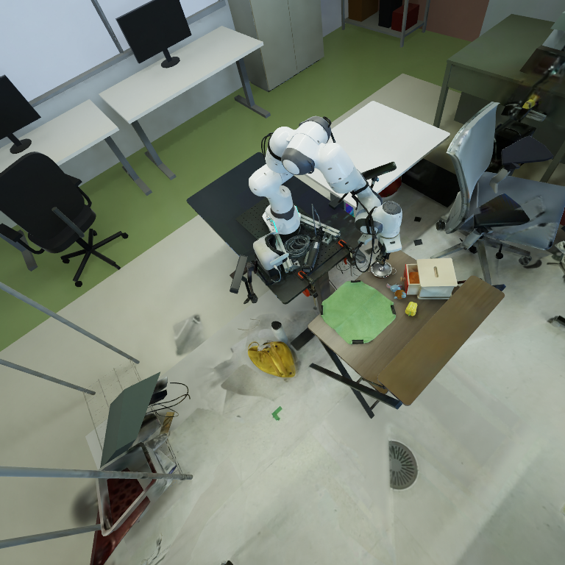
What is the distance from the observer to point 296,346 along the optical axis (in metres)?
2.222

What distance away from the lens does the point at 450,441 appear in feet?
5.912

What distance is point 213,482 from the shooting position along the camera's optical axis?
6.262ft

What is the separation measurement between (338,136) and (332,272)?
0.958 m

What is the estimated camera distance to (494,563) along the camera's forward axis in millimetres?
1521

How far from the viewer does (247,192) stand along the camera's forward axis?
2015 millimetres

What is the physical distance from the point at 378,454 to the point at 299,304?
107.0cm

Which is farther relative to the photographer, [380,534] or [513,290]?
[513,290]

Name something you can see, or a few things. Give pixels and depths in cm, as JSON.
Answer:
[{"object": "green cloth", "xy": [352, 317], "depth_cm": 152.8}, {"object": "wooden box", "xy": [438, 281], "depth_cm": 142.9}]

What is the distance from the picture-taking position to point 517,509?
160.5 centimetres

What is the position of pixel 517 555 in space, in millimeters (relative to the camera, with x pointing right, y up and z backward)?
(1095, -1270, -1522)

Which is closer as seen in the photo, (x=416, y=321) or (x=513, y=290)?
(x=416, y=321)

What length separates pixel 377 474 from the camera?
178.4cm

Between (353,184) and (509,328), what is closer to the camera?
(353,184)

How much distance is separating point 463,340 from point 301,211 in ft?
3.370

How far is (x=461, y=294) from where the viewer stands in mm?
1362

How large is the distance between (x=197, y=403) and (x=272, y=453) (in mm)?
595

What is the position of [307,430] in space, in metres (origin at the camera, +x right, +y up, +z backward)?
(0.152, -0.889, -1.960)
